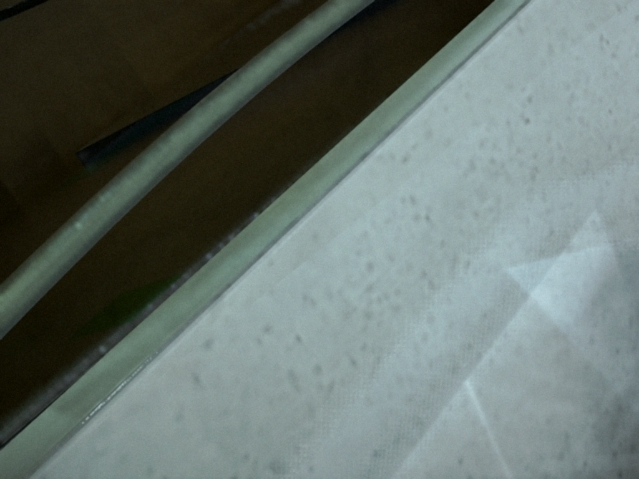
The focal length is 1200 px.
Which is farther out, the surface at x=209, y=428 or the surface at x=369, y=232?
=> The surface at x=369, y=232
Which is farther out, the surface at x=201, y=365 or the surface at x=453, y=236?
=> The surface at x=453, y=236
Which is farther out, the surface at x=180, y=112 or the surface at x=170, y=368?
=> The surface at x=180, y=112
